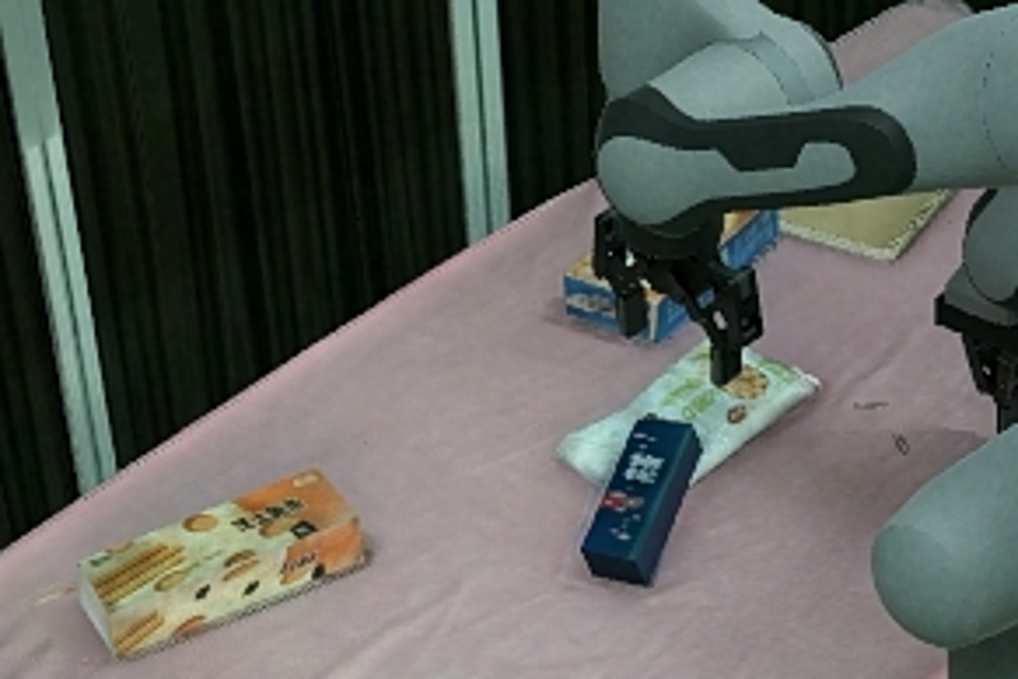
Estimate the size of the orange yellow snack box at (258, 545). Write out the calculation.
Physical size ≈ 24.0 cm
Opposite edges: (87, 613), (352, 508)
Size in the image = √((352 − 87)² + (613 − 508)²) = 285 px
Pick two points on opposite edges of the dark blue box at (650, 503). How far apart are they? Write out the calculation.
Physical size ≈ 6.0 cm
Opposite edges: (609, 486), (675, 514)
Size in the image = √((675 − 609)² + (514 − 486)²) = 72 px
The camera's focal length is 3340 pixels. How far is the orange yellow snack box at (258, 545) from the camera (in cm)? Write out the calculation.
Distance from the camera = focal length × physical size / size in the image = 3340 × 24.0 / 285 = 281.3 cm
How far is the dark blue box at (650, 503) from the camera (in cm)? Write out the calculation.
Distance from the camera = focal length × physical size / size in the image = 3340 × 6.0 / 72 = 278.3 cm
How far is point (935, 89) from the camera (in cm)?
201.6
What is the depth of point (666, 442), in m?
2.829
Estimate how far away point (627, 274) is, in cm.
243.2
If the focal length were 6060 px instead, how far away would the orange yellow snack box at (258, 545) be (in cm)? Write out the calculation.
Distance from the camera = focal length × physical size / size in the image = 6060 × 24.0 / 285 = 510.3 cm
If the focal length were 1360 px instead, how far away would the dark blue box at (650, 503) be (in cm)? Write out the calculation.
Distance from the camera = focal length × physical size / size in the image = 1360 × 6.0 / 72 = 113.3 cm
